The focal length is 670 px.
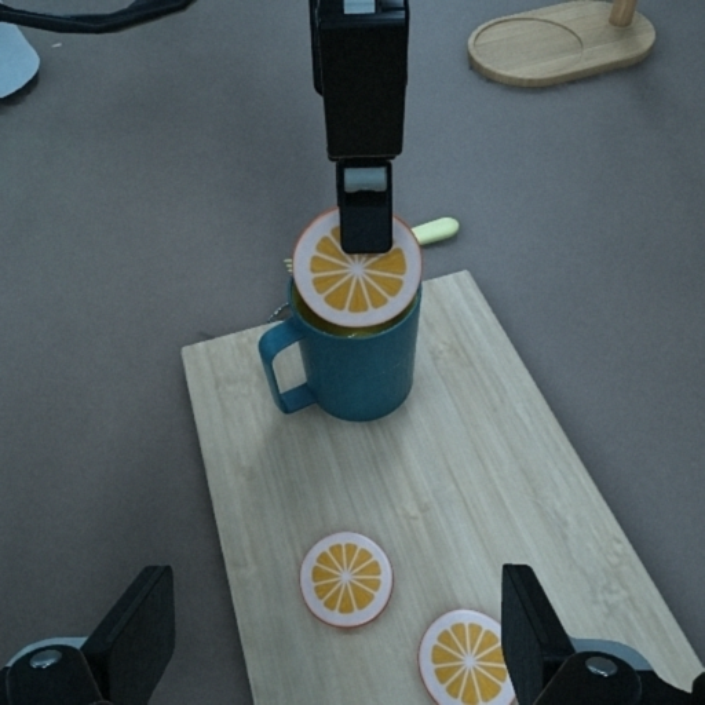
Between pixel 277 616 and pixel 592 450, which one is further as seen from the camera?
pixel 592 450

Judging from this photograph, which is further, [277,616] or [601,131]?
[601,131]

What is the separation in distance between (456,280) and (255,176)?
0.796 feet

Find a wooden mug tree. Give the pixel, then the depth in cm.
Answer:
(613, 33), 75.7 cm

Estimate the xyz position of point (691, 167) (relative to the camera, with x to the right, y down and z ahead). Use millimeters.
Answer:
(322, -176, 634)

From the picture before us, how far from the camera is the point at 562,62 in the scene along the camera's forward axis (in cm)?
73.2

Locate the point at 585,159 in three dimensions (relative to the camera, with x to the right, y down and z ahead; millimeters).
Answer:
(226, -188, 648)

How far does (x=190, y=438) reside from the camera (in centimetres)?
48.2

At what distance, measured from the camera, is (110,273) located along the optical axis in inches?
22.99

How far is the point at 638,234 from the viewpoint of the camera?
23.00 inches

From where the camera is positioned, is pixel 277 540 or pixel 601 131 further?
pixel 601 131

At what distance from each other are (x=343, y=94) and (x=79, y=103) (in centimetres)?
63.6

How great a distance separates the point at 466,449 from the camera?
445 millimetres

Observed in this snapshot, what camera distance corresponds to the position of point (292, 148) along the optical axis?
0.68 m

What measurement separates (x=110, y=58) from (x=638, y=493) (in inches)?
29.22

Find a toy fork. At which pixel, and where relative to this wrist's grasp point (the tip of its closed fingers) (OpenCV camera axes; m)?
(437, 234), offset (0.077, -0.160, 0.418)

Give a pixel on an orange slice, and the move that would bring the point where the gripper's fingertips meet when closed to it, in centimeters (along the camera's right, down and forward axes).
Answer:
(342, 293), offset (-0.1, -8.3, 13.0)

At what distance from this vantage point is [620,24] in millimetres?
762

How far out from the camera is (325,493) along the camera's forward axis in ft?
1.41

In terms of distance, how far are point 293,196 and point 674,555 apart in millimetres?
434
